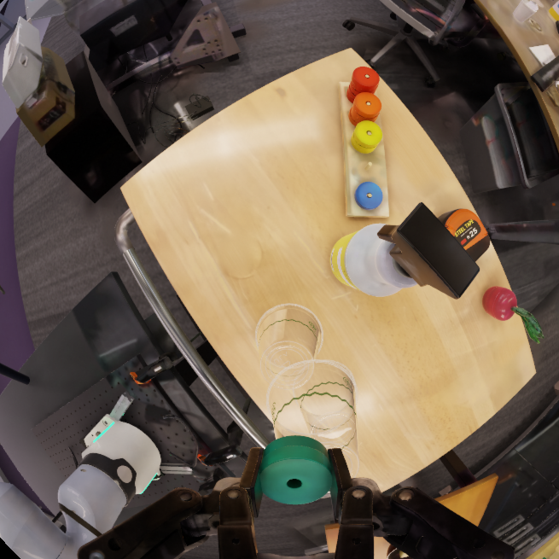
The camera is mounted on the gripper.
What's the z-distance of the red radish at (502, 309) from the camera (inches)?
11.9
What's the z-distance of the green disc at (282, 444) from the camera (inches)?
4.8
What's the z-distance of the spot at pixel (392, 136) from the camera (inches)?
13.5
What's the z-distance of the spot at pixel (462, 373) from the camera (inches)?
14.3
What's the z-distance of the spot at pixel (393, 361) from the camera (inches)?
14.4
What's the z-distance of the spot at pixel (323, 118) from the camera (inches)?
13.7
